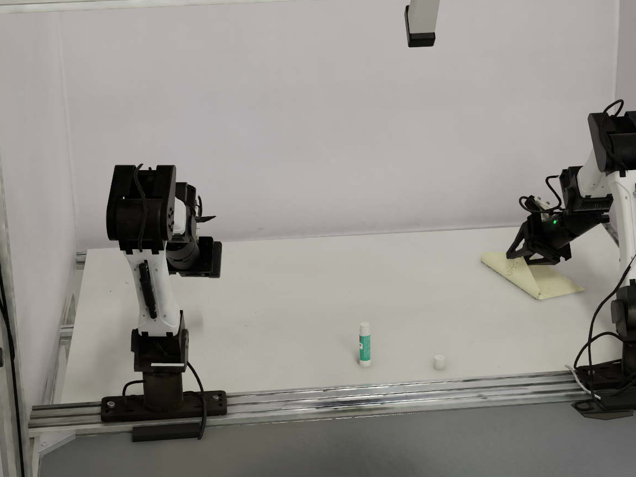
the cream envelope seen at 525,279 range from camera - 9.4 feet
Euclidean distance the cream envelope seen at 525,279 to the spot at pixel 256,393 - 2.2 feet
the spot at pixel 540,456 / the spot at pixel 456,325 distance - 1.6 feet
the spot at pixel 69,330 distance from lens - 9.1 feet
